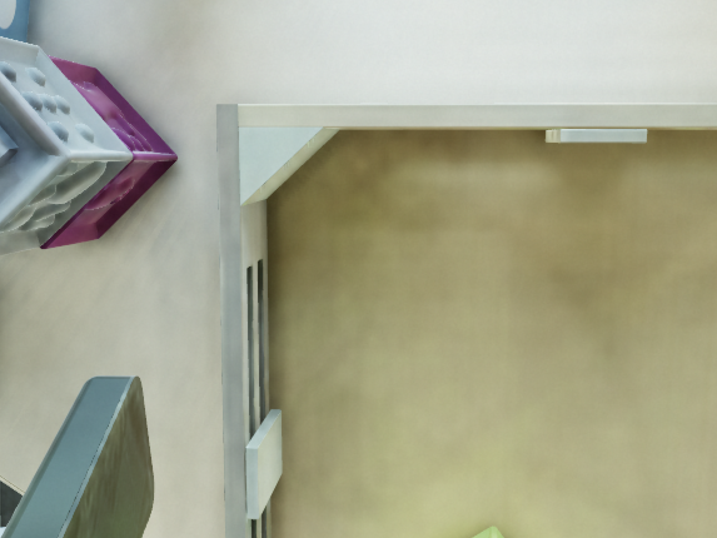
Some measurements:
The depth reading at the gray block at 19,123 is 281mm.
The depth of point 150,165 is 378mm.
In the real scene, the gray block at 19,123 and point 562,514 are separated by 273mm, point to point.
